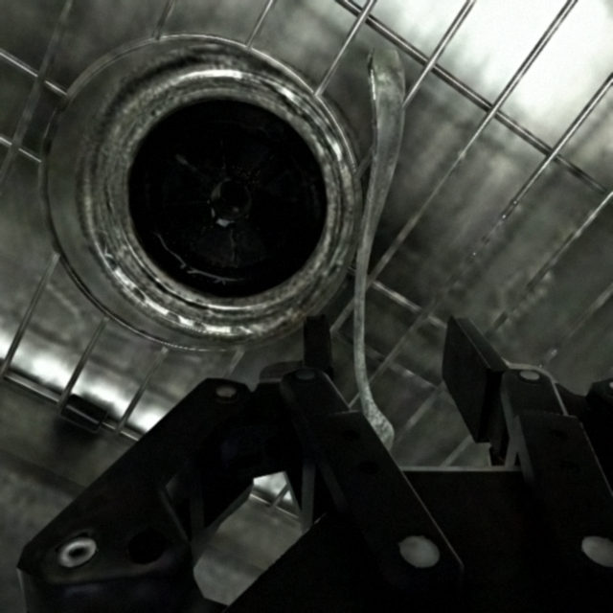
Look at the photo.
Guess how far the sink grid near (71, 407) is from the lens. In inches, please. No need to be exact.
9 in.

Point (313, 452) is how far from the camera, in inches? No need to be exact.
4 in.

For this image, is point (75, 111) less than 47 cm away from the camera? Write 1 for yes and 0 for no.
1

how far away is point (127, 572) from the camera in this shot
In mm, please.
73 mm.

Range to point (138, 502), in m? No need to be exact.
0.08 m.

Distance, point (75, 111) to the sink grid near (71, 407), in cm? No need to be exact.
12 cm.

